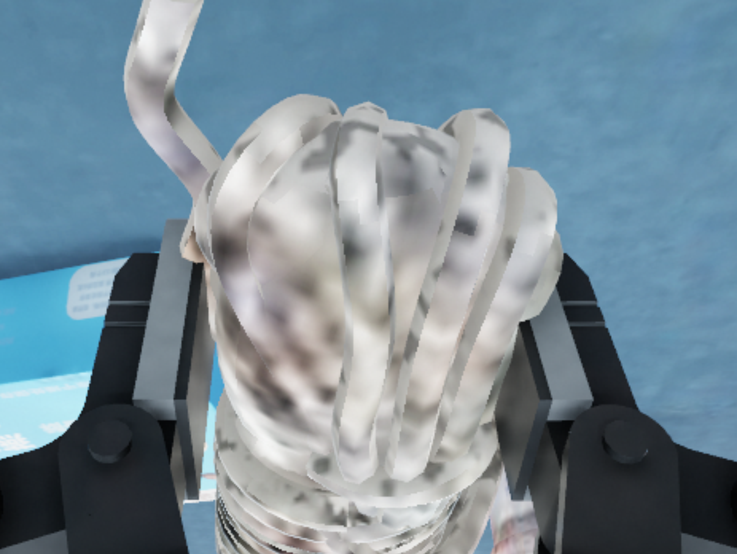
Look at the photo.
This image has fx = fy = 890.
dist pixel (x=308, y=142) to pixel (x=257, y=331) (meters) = 0.03
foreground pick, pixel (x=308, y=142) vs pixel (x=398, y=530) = pixel (x=308, y=142)
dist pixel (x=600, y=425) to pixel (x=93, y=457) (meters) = 0.06
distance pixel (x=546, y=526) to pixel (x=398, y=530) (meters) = 0.04
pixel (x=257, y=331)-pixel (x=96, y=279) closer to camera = pixel (x=257, y=331)
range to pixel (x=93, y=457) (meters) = 0.10
